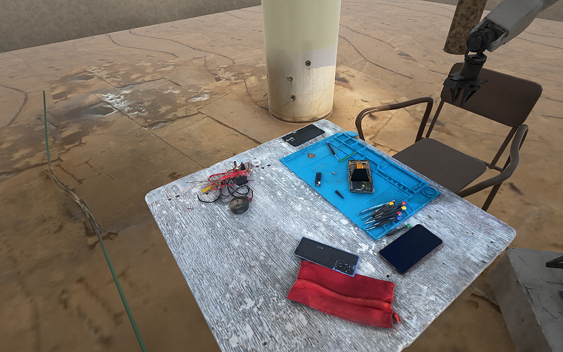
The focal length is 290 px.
3D dist the blue silicone repair mat located at (418, 190) to the red zip pouch located at (310, 291) ... 0.50 meters
the blue edged black slab located at (332, 257) range from camera ... 0.77 meters
depth reading for the blue silicone repair mat located at (418, 190) ... 0.93 meters
camera depth of the red zip pouch located at (310, 291) ... 0.68 meters
the blue edged black slab located at (332, 257) / the black phone case located at (315, 133) distance ... 0.60 meters
